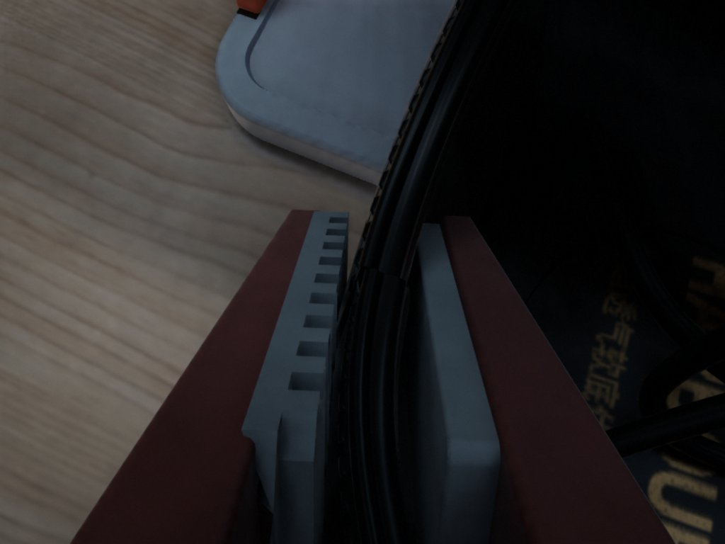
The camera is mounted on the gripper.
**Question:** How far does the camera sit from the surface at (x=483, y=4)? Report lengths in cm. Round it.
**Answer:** 5 cm

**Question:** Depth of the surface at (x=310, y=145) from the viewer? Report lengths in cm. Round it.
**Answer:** 16 cm

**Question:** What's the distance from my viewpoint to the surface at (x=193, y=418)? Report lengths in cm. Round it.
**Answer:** 3 cm

